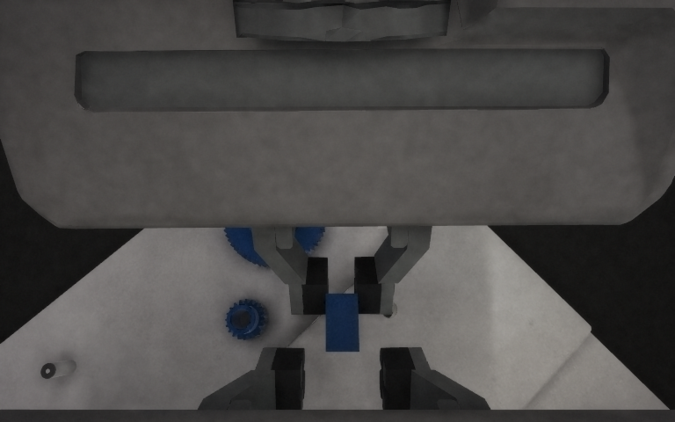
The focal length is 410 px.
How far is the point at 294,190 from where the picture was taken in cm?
12.3

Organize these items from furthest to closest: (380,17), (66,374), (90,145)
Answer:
(66,374), (90,145), (380,17)

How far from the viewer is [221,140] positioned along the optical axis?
4.57 inches

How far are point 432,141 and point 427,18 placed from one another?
0.033 meters

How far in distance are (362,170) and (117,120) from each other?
0.070 metres

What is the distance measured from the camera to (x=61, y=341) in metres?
0.234

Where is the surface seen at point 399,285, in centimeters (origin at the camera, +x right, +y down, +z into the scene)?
(3.5, 4.2, 22.9)

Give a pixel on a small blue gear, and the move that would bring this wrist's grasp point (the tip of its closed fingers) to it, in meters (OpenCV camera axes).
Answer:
[230,323], offset (-0.058, 0.004, 0.067)

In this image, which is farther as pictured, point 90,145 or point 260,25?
point 90,145

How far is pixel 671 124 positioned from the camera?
0.362 ft

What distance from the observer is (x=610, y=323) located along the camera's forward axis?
0.243 meters

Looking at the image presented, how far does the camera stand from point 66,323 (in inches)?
9.32

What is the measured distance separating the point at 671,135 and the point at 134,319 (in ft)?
0.846

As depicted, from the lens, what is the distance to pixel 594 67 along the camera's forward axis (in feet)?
0.359

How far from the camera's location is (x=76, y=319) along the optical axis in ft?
0.779

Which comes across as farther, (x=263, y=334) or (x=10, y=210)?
(x=10, y=210)

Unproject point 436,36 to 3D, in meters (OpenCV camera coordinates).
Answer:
(0.025, -0.044, 0.103)

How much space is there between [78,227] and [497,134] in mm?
132
